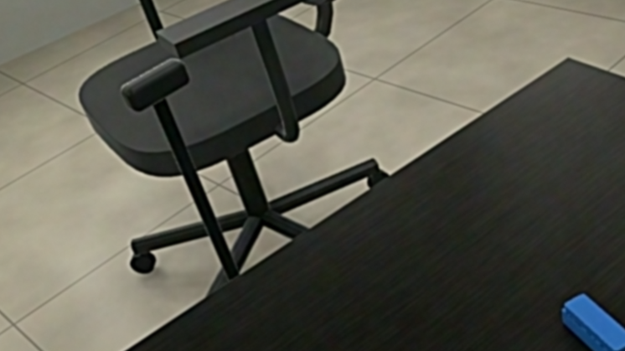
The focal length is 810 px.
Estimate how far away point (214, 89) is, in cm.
152.9
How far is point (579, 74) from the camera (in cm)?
81.4
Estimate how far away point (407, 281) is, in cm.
62.5
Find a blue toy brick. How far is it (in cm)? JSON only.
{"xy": [593, 328], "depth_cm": 53.2}
